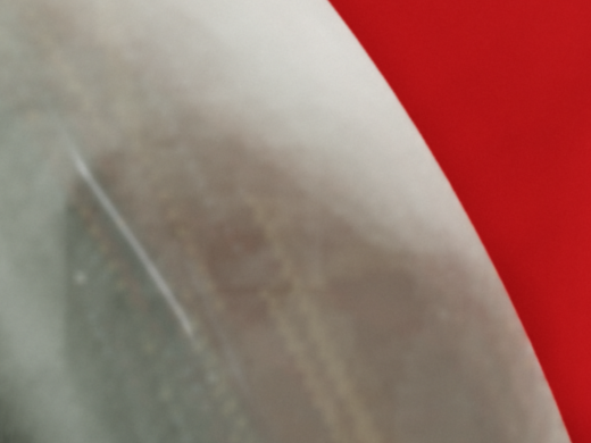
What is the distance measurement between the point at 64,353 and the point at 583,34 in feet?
0.183

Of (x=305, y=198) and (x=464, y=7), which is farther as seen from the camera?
(x=464, y=7)

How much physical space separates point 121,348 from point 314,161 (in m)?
0.015

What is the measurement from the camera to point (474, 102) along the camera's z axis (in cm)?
8.8

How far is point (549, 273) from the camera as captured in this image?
0.292 feet

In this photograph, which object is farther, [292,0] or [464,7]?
[464,7]

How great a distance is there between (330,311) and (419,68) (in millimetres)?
46

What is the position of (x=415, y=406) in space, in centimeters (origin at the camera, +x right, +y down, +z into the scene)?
(0.7, 1.0, 5.0)

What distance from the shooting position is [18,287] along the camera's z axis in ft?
0.166

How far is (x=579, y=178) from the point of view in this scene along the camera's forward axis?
8.5cm

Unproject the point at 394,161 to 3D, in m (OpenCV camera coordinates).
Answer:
(0.006, -0.004, 0.054)

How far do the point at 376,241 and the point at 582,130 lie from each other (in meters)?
0.040

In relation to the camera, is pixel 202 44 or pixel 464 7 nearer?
pixel 202 44

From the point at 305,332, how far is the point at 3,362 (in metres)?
0.019

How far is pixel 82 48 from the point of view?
52 millimetres

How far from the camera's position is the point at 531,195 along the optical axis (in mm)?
88

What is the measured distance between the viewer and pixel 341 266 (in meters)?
0.051

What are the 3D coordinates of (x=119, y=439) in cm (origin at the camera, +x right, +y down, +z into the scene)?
(-1.0, 1.2, 4.8)

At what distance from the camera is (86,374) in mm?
48

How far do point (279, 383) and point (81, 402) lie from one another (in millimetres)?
11

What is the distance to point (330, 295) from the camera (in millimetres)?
50
